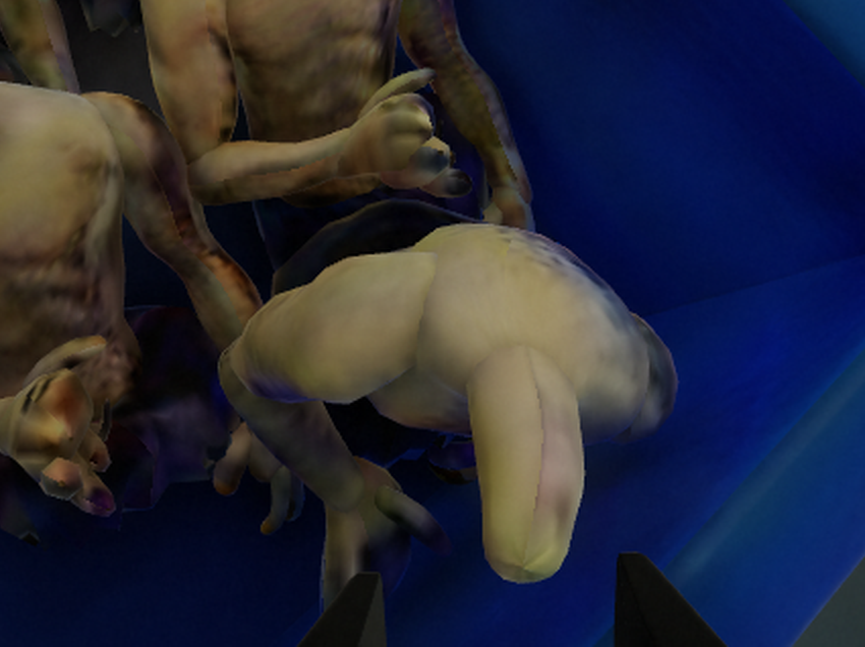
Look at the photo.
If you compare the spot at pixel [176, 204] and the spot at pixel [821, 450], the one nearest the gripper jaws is the spot at pixel [821, 450].
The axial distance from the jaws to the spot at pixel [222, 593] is 97 mm.
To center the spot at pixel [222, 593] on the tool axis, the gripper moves 67 mm to the left and 91 mm down.
